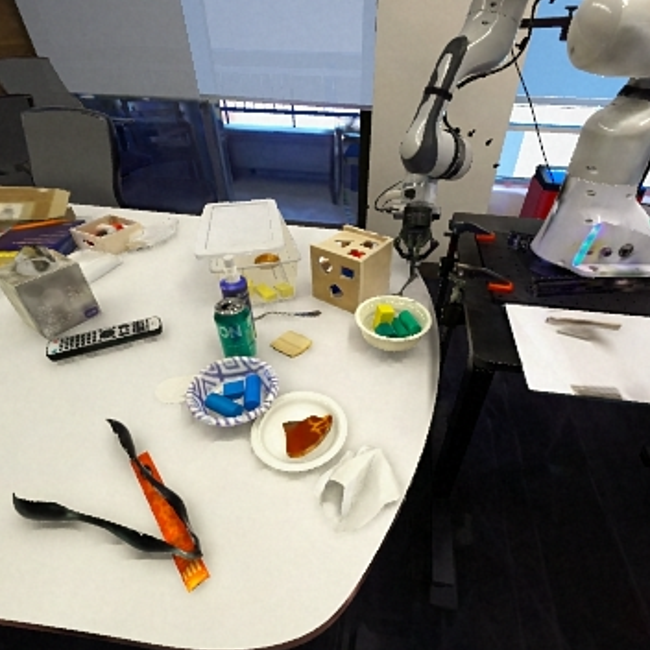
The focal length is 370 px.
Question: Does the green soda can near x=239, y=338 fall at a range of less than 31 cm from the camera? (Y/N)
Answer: N

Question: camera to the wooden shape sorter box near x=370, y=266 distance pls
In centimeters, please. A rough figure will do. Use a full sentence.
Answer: In camera coordinates, the wooden shape sorter box near x=370, y=266 has a depth of 81 cm.

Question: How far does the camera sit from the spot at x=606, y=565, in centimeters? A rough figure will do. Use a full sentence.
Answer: Measured from the camera, the spot at x=606, y=565 is 105 cm away.

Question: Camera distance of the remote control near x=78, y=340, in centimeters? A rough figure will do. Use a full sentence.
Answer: Relative to the camera, the remote control near x=78, y=340 sits at a depth of 78 cm.

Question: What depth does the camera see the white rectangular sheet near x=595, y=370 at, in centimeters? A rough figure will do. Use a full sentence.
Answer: The distance between the lens and the white rectangular sheet near x=595, y=370 is 49 cm.

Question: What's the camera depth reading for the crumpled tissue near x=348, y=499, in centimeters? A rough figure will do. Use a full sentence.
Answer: The crumpled tissue near x=348, y=499 appears at a camera distance of 49 cm.

